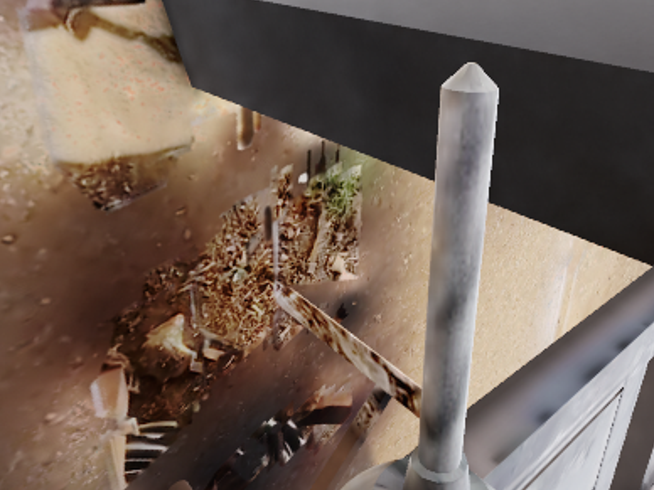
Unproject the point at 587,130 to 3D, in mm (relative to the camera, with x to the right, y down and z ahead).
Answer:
(176, -78, 383)

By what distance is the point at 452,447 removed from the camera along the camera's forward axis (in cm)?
7.7

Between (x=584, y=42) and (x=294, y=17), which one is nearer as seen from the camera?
(x=584, y=42)

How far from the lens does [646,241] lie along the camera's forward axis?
392mm

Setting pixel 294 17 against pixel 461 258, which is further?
pixel 294 17

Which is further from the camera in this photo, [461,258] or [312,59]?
[312,59]

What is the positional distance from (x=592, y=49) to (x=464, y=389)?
14.30 inches

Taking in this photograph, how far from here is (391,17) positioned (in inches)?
19.12

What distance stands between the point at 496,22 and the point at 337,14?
14.8 cm

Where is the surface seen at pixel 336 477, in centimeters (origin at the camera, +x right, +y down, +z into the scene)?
(1.6, 36.1, 92.7)

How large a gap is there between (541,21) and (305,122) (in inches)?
11.55

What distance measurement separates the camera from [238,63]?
27.42 inches

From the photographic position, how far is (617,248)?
0.414 metres

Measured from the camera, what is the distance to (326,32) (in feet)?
1.780

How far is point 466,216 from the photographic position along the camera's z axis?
0.207 feet

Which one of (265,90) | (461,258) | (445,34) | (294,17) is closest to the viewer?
(461,258)

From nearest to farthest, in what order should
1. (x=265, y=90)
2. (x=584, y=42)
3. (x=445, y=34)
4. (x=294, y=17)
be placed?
1. (x=584, y=42)
2. (x=445, y=34)
3. (x=294, y=17)
4. (x=265, y=90)

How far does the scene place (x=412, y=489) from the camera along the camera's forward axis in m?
0.081

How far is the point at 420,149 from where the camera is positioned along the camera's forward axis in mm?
526

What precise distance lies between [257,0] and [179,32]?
0.686ft

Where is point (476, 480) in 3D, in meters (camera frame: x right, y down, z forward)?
(0.023, 0.036, 0.088)

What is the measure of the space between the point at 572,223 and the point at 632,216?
0.051 metres

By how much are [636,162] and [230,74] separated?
50.5cm
